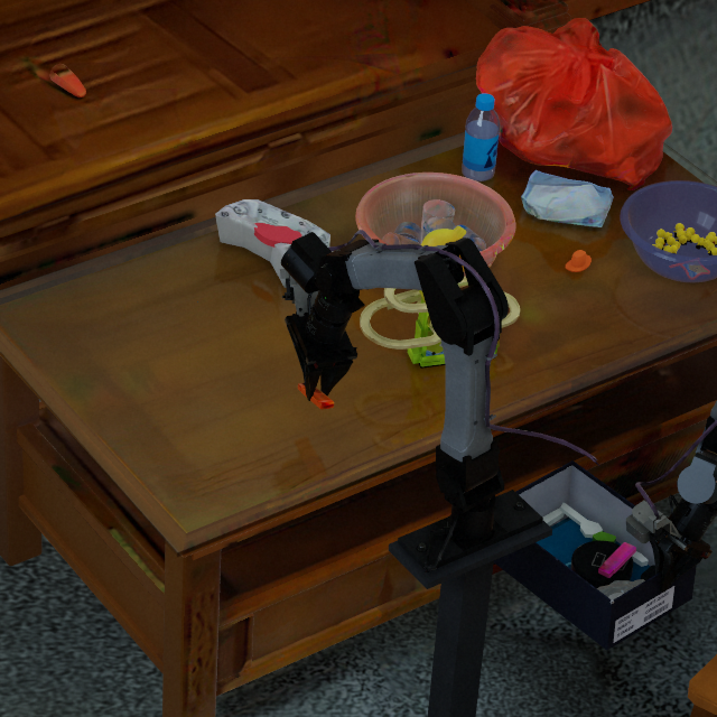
what is distance of the red plastic bag @ (x=611, y=99) to the camera
Round it.
~4.6 metres
what is distance of the tissue packet @ (x=543, y=189) to the camera
Round it.
~4.7 metres
what is distance of pixel (x=646, y=521) to the camera
Round it.
~4.0 metres
what is distance of the water bottle @ (x=485, y=150) to the camera
Round it.
~4.7 metres
what is distance of pixel (x=511, y=132) to the camera
Round it.
~4.7 metres
what is distance of the dark blue box @ (x=651, y=603) to the camera
Round it.
~4.1 metres
